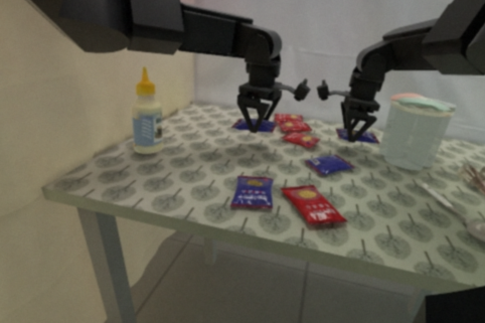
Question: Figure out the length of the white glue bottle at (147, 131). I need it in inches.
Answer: 4.8 in.

